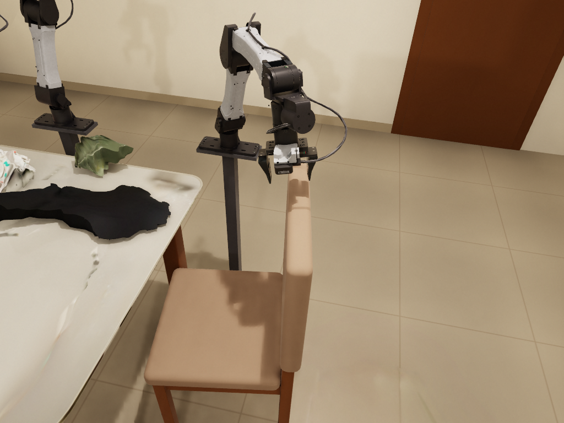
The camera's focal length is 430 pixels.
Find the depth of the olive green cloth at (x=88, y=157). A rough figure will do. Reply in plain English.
Along the camera's viewing axis, the olive green cloth at (x=88, y=157) is 1.4 metres out.

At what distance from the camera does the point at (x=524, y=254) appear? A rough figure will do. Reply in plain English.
The camera sees the point at (x=524, y=254) at a depth of 2.4 metres.

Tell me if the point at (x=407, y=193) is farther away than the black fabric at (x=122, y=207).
yes

